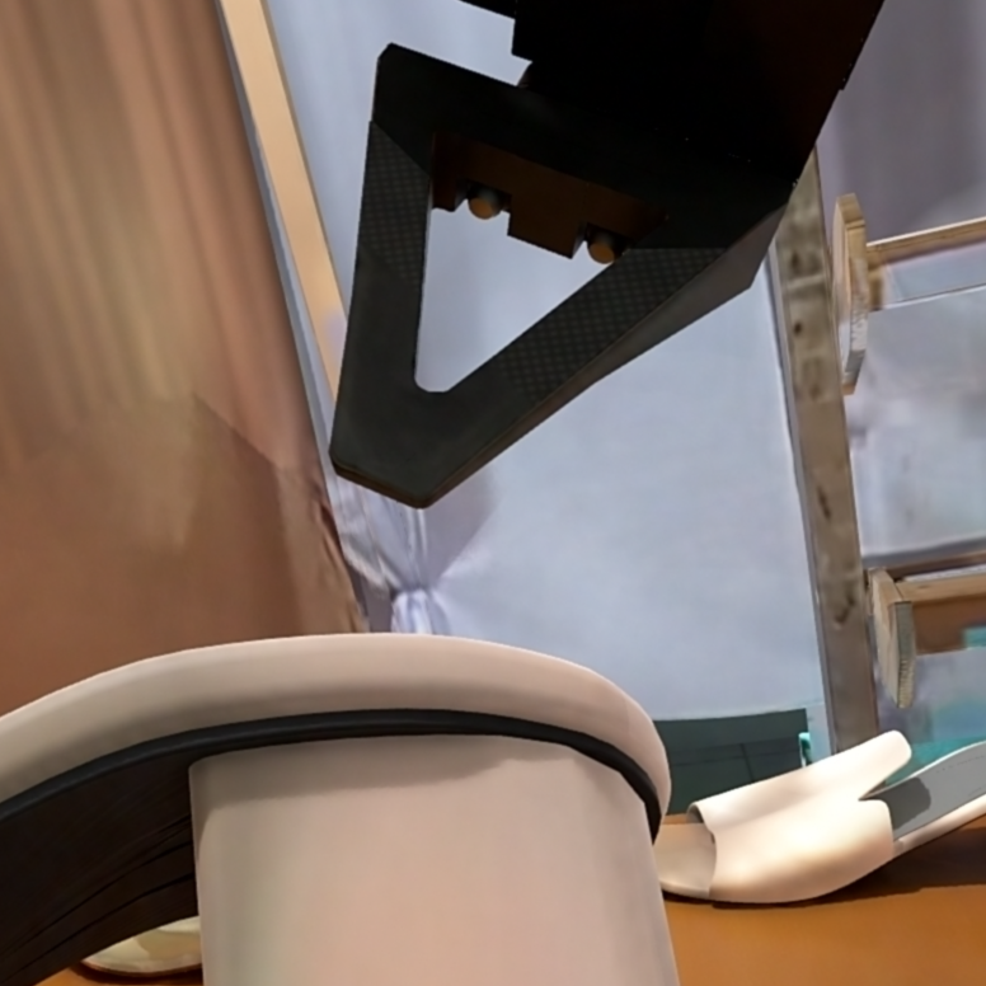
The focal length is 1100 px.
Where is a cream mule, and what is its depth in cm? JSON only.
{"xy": [773, 853], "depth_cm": 55.9}
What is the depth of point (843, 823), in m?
0.546
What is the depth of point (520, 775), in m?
0.093
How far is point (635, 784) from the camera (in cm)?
10.3
